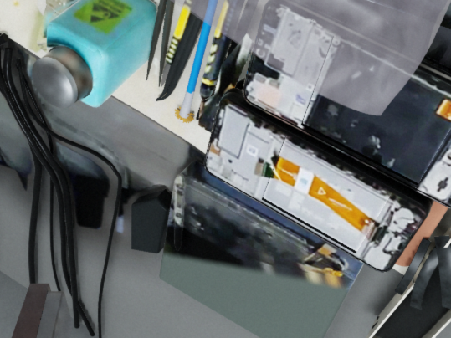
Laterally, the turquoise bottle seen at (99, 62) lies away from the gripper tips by 3.5 inches to the left.
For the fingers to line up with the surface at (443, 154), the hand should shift 4.6 inches to the right.
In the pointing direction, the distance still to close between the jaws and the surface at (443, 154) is 8.5 inches.
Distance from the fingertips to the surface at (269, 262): 15.9 inches.
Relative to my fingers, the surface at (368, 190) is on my right.
